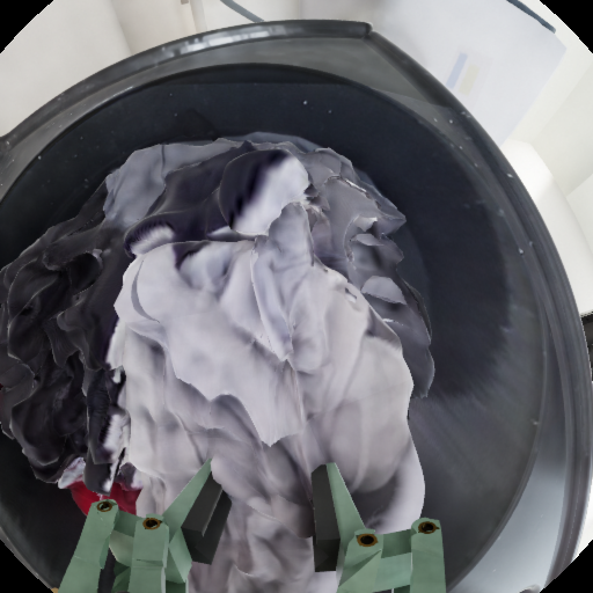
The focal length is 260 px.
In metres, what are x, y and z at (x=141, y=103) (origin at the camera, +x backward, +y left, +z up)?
(-0.178, 0.151, 0.189)

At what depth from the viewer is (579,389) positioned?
8.7 cm

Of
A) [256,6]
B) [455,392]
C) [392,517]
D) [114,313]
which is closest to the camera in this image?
[392,517]

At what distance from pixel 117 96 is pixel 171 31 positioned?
911 millimetres

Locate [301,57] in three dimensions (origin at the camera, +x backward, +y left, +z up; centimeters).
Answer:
(-17.2, -0.5, 21.9)

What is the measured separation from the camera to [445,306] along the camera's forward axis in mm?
184

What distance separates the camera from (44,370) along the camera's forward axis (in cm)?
13.1

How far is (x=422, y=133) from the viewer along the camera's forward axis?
150 millimetres

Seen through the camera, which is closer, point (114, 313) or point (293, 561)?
point (293, 561)

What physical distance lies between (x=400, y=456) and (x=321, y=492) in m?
0.052

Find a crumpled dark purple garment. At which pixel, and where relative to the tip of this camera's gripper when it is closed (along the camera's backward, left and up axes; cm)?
(222, 183), offset (0.3, 1.9, 13.9)

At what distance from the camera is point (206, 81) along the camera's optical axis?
178 mm

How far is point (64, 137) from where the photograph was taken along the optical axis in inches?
6.17

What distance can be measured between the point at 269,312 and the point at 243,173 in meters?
0.058

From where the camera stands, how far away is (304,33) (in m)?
0.190

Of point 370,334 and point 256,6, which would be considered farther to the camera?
point 256,6

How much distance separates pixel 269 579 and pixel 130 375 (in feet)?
0.446

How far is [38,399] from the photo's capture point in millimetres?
108
